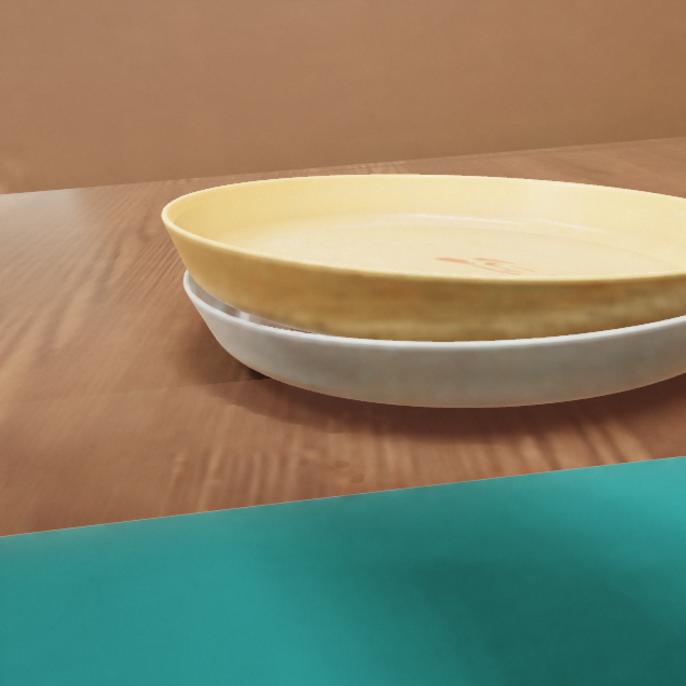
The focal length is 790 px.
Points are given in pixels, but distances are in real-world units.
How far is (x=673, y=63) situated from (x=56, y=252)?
0.488m

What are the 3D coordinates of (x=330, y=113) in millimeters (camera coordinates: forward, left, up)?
(614, 10, 178)

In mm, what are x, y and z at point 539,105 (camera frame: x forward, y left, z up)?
(622, -155, 187)

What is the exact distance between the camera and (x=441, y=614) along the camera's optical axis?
0.103m

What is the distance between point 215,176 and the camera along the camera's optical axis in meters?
0.625

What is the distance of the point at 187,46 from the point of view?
1.937 feet

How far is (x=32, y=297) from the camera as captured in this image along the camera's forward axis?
13.16 inches

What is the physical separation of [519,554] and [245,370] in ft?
0.458

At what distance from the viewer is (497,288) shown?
16.6 centimetres

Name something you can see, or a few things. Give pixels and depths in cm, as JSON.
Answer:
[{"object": "white plate", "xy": [372, 360], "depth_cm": 18.1}]

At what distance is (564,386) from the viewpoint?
0.593 ft

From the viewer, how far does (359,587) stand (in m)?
0.109

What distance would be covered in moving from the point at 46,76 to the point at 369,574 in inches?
22.77

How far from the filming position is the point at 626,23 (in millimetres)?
605

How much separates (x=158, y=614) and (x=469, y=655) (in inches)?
1.65

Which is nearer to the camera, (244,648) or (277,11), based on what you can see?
(244,648)

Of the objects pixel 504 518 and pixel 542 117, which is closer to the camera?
pixel 504 518

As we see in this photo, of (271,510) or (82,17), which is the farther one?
(82,17)
